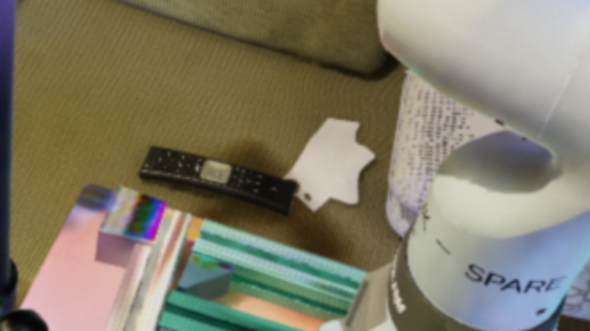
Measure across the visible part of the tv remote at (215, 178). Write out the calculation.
Physical size ~ 19.3 cm
Edges: (145, 160), (293, 198)
Size in pixels = sqrt((293 - 145)**2 + (198 - 160)**2) = 153 px
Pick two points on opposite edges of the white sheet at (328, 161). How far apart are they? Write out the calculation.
Physical size ~ 8.7 cm
Edges: (305, 145), (357, 182)
Size in pixels = sqrt((357 - 305)**2 + (182 - 145)**2) = 64 px
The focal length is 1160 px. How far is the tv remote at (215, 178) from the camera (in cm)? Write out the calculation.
Distance = focal length * physical size / size in pixels = 1160 * 19.3 / 153 = 146.3 cm
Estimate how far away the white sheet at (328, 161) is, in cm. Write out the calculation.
Distance = focal length * physical size / size in pixels = 1160 * 8.7 / 64 = 157.7 cm
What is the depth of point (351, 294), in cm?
95.7
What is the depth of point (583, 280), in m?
1.287
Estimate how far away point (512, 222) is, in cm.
70.1
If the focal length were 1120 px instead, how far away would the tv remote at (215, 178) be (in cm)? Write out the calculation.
Distance = focal length * physical size / size in pixels = 1120 * 19.3 / 153 = 141.3 cm
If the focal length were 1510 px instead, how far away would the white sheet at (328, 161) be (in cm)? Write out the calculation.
Distance = focal length * physical size / size in pixels = 1510 * 8.7 / 64 = 205.3 cm
